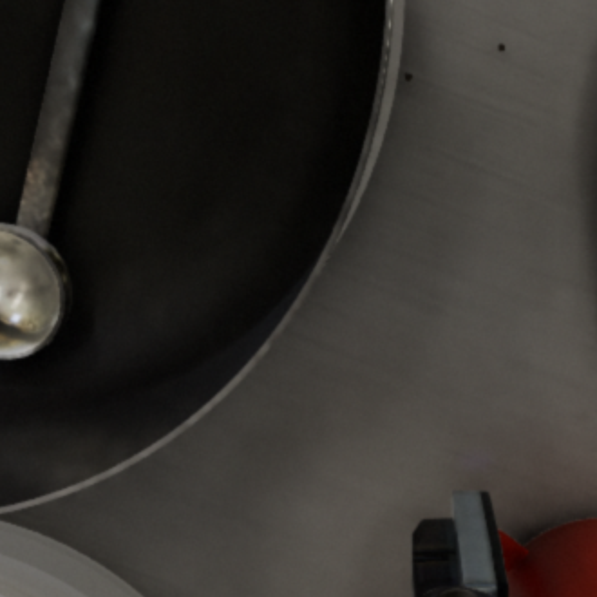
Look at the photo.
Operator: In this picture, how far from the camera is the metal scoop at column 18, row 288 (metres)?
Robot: 0.318 m
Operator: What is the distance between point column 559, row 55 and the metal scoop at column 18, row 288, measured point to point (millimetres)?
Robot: 188 mm
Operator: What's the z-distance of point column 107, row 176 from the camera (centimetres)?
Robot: 30.8 cm
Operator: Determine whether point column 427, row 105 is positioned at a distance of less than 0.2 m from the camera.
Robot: no
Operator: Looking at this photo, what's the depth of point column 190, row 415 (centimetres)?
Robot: 21.3 cm
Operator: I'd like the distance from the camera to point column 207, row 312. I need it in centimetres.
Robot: 30.1 cm
